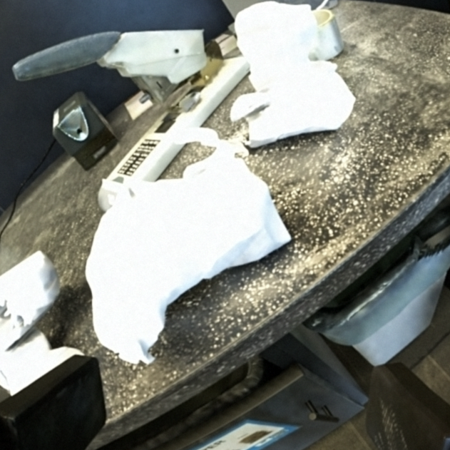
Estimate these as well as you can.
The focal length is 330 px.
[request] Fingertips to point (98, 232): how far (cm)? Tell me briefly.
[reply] Roughly 19.2 centimetres.
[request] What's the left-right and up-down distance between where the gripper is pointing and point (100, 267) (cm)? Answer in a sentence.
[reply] The offset is 10.2 centimetres left and 1.8 centimetres up.
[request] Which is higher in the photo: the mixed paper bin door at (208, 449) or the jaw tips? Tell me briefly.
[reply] In the photo, the jaw tips appear higher than the mixed paper bin door at (208, 449).
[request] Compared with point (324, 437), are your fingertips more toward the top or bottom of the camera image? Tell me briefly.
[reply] The fingertips are nearer the top of the camera image than point (324, 437).
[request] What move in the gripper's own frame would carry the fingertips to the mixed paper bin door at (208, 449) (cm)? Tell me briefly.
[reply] About 6.0 centimetres left, 27.4 centimetres down and 31.7 centimetres forward.
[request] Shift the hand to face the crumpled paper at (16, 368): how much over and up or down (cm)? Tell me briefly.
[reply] Approximately 20.9 centimetres left and 8.6 centimetres down.
